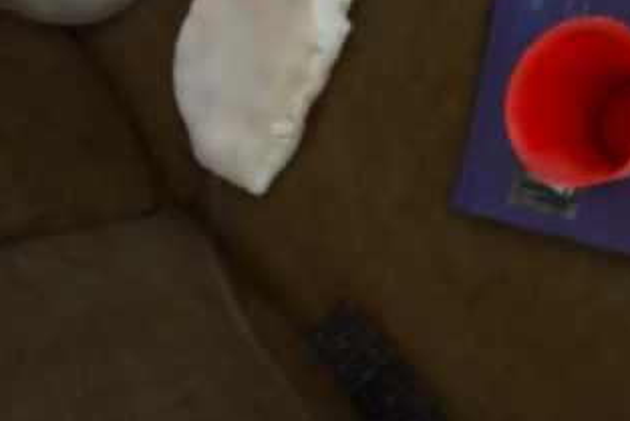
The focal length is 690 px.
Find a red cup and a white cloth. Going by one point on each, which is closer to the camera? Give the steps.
Red cup: at (592, 109), depth ≈ 40.2 cm
White cloth: at (262, 59), depth ≈ 54.7 cm
Compare the depths: 40.2 < 54.7
Closer to the camera: red cup
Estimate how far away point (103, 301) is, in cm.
51.3
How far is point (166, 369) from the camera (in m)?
0.471
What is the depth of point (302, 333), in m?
0.597
